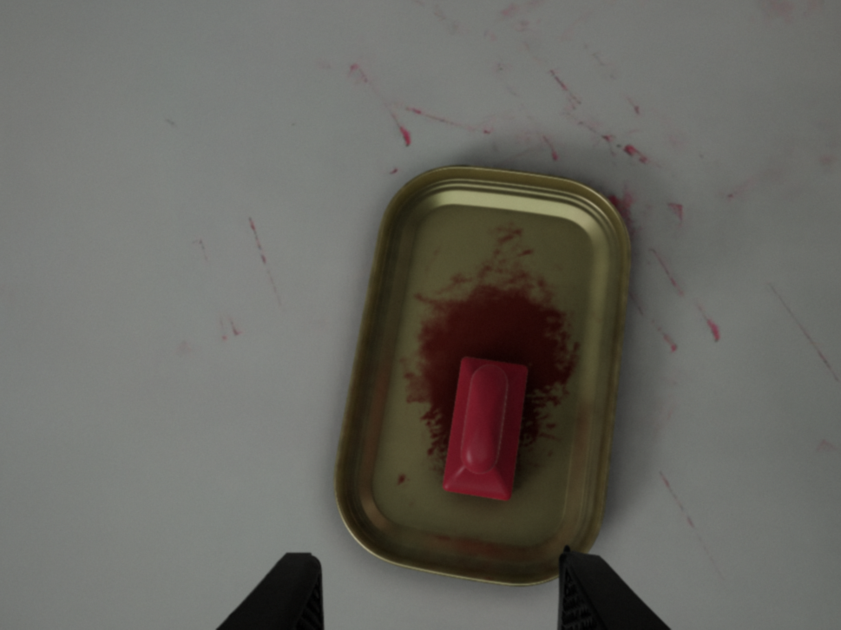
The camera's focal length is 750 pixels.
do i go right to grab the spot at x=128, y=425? No.
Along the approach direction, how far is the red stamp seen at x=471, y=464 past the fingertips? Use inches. Around 3.1 in.
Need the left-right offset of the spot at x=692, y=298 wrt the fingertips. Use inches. Right by 3.4 in.
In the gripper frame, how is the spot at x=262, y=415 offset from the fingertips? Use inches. Left by 2.4 in, down by 0.9 in and forward by 5.4 in.
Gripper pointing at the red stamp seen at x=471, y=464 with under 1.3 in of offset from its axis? Yes.
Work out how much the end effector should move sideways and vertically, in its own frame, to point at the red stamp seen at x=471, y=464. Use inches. Right by 0.3 in and down by 0.5 in.
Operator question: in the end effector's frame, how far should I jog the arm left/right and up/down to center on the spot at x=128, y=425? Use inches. Left by 4.2 in and down by 1.0 in.
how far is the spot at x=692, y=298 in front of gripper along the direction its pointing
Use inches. Around 5.7 in.
